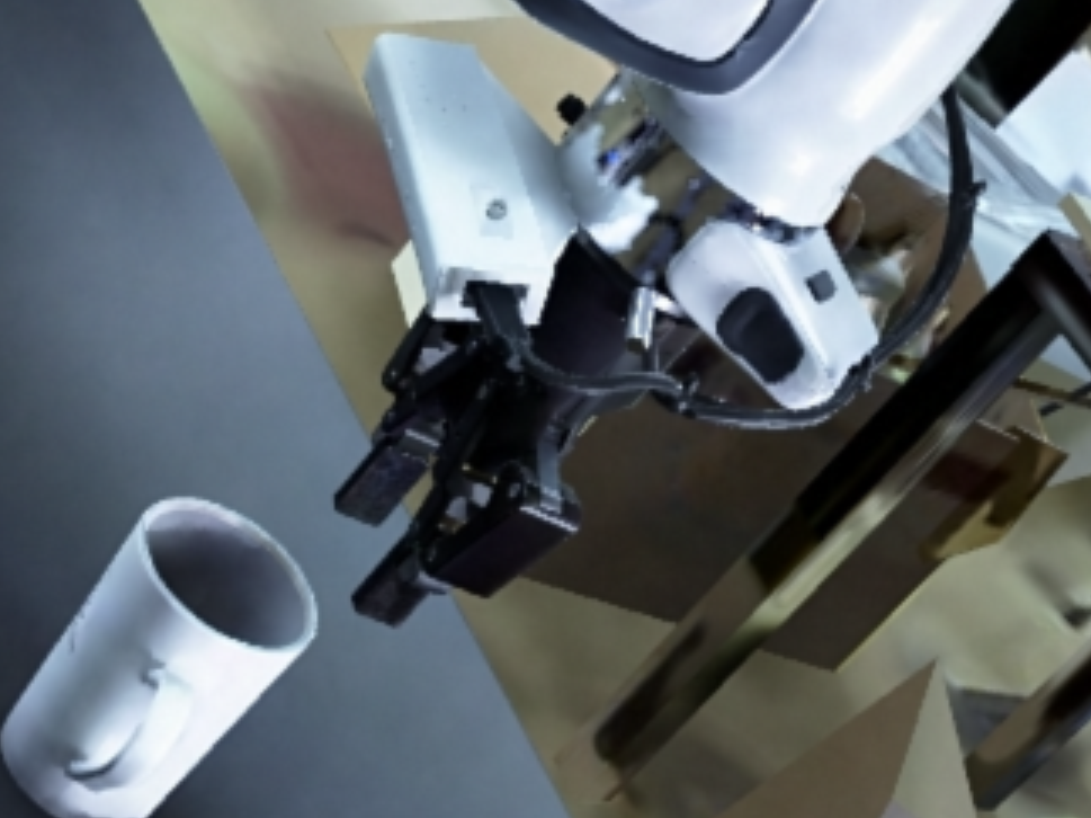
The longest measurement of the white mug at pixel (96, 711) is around 5.7in.
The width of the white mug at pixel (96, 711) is 3.0in.
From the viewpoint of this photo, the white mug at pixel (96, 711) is 43.3in away.
